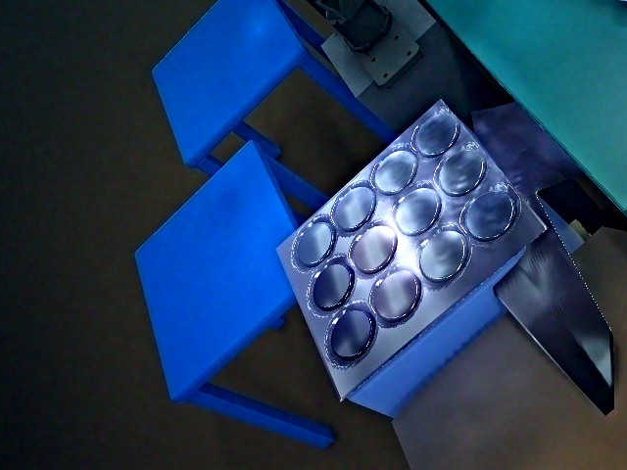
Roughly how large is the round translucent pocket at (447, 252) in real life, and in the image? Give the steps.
True span ≈ 6.2 cm
Edges: (424, 276), (463, 237)
Span in the image = sqrt((463 - 424)^2 + (276 - 237)^2) = 55 px
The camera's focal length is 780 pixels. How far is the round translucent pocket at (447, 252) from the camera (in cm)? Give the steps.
Distance from the camera = focal length * true span / span in the image = 780 * 6.2 / 55 = 87.9 cm
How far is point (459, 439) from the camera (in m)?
0.821
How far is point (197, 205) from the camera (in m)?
1.656
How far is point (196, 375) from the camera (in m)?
1.436
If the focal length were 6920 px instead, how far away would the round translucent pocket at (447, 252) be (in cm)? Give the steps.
Distance from the camera = focal length * true span / span in the image = 6920 * 6.2 / 55 = 780.1 cm
